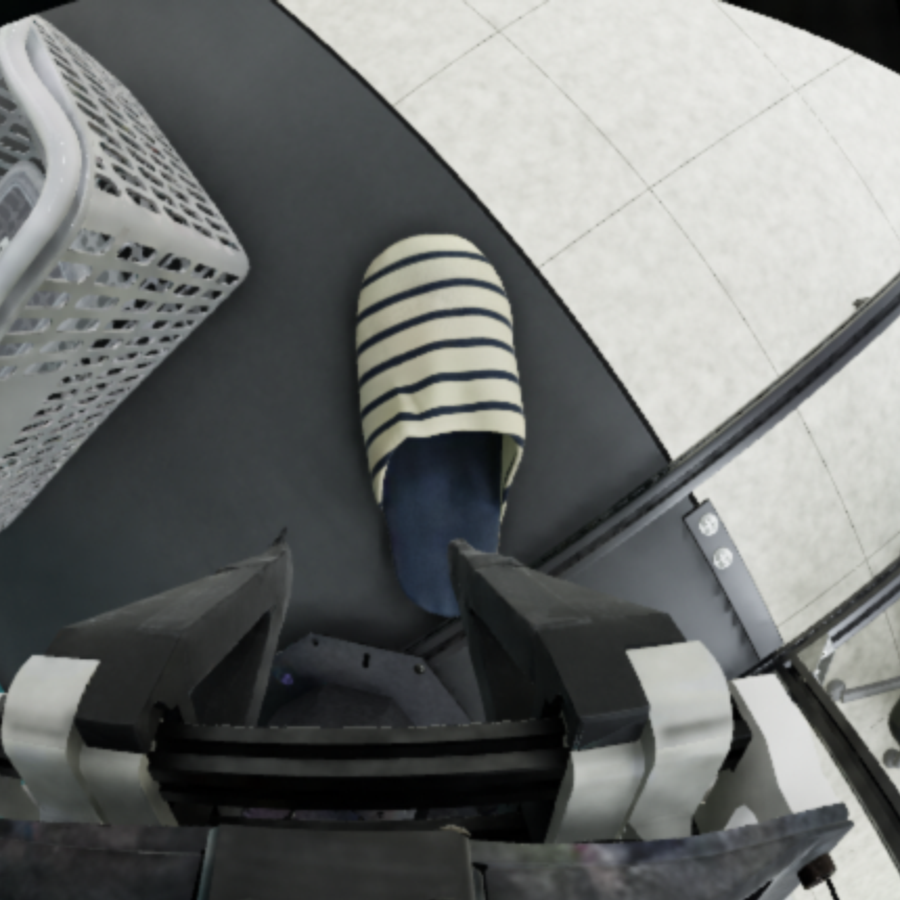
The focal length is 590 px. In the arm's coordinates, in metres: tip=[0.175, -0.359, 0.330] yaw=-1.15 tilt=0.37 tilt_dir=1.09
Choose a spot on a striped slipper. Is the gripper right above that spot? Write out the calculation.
Striped slipper: pixel (415, 373)
Going straight down, the gripper lands at: (459, 447)
Gap right in the image ≈ -0.022 m
Gap up in the image ≈ 0.049 m
Image right, in the arm's axes = (cos(yaw), sin(yaw)) = (cos(-1.15), sin(-1.15)) = (0.408, -0.913)
Image up, in the arm's axes = (-sin(yaw), cos(yaw)) = (0.913, 0.408)
Move = gap right · image right + gap up · image up = -0.022 · (0.408, -0.913) + 0.049 · (0.913, 0.408) = (0.036, 0.040) m
New position = tip + move = (0.175, -0.359) + (0.036, 0.040) = (0.211, -0.319) m
Distance to move = √(0.036² + 0.040²) = 0.054 m
Lined up (within 0.02 m)? 0.054 ≥ 0.02, so no
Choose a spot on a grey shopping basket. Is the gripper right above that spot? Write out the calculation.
Grey shopping basket: pixel (47, 109)
Going straight down, the gripper lands at: (459, 447)
Gap right in the image ≈ -0.105 m
Gap up in the image ≈ 0.150 m
Image right, in the arm's axes = (cos(yaw), sin(yaw)) = (cos(-1.15), sin(-1.15)) = (0.408, -0.913)
Image up, in the arm's axes = (-sin(yaw), cos(yaw)) = (0.913, 0.408)
Move = gap right · image right + gap up · image up = -0.105 · (0.408, -0.913) + 0.150 · (0.913, 0.408) = (0.094, 0.157) m
New position = tip + move = (0.175, -0.359) + (0.094, 0.157) = (0.269, -0.202) m
Distance to move = √(0.094² + 0.157²) = 0.183 m
Lined up (within 0.02 m)? 0.183 ≥ 0.02, so no
